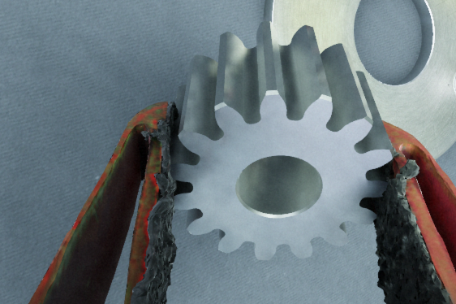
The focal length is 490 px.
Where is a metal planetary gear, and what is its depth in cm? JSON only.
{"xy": [245, 132], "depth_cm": 8.2}
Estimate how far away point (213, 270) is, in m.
0.204
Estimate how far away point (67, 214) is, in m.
0.177
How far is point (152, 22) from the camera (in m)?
0.190
